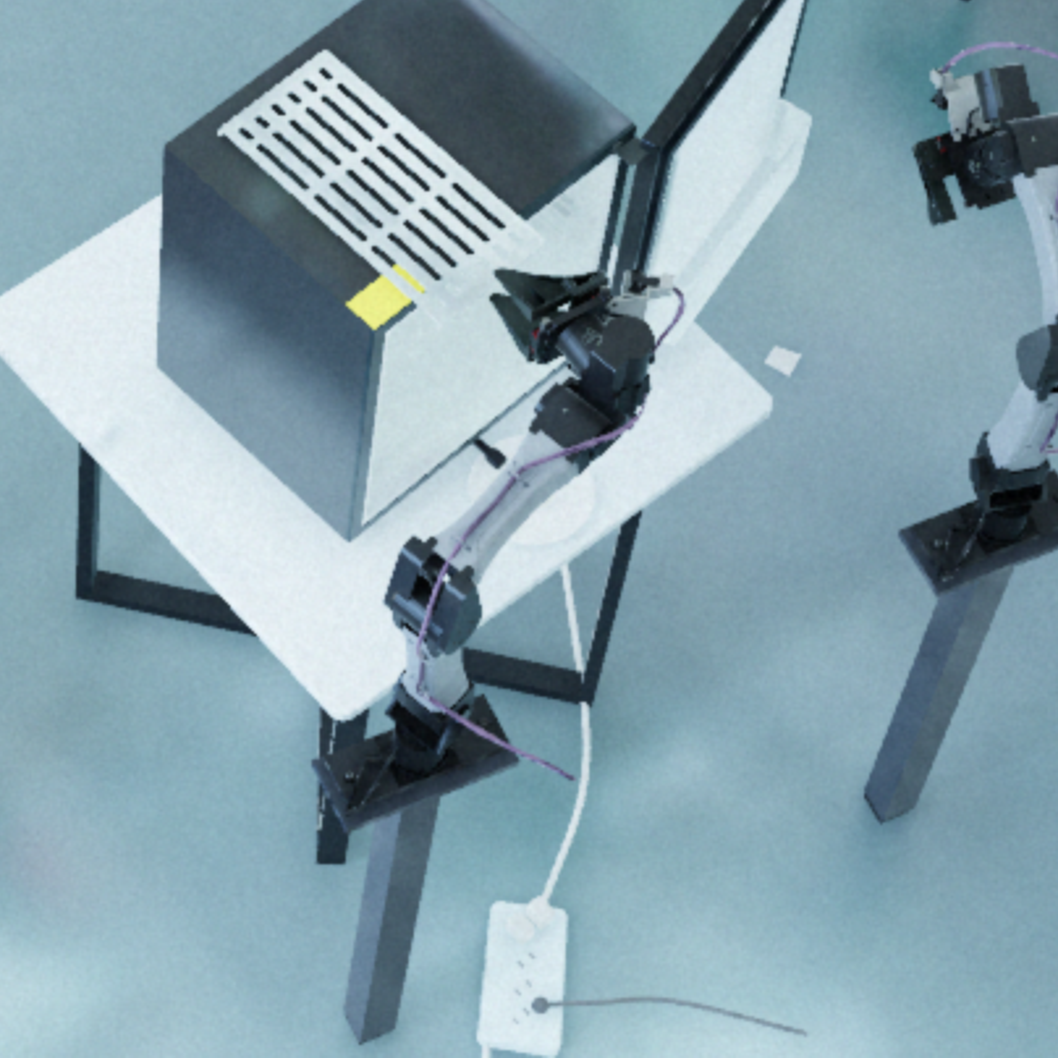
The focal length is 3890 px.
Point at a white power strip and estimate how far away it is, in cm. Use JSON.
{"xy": [532, 972], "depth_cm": 520.8}
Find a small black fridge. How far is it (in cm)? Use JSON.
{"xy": [391, 401], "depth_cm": 479.7}
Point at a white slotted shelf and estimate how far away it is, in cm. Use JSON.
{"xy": [281, 98], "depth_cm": 449.4}
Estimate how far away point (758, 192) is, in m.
4.845
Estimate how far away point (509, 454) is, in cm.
482.6
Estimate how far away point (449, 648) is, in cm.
422.9
